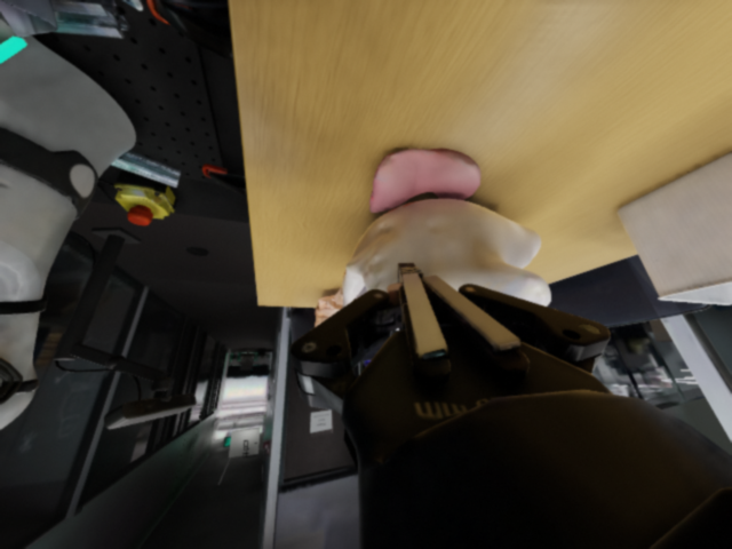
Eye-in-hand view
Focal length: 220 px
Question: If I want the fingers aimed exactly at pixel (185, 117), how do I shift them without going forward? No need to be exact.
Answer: left 11 inches and up 6 inches

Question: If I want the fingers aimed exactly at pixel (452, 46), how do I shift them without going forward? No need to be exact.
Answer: right 2 inches and up 6 inches

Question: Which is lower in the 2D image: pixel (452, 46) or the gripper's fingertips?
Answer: the gripper's fingertips

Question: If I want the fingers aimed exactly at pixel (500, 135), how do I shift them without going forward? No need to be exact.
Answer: right 5 inches and up 4 inches

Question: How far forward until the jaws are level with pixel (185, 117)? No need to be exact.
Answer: about 10 inches

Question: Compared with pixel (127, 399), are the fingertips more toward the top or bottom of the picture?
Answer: top

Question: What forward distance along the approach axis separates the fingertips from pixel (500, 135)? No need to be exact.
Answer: about 5 inches

